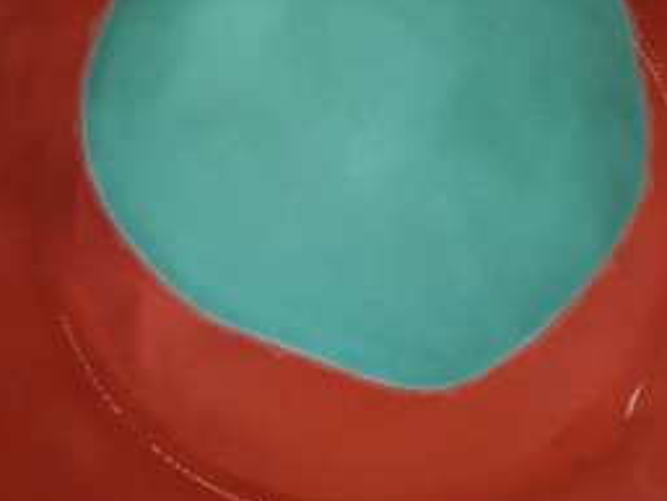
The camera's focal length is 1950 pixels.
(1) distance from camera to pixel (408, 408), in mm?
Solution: 274
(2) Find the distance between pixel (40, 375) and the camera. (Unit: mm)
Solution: 264
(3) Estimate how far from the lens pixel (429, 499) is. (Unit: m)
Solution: 0.28
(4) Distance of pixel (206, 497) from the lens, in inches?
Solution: 11
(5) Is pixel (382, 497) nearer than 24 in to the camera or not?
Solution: yes
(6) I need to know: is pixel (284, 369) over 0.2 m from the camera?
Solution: yes
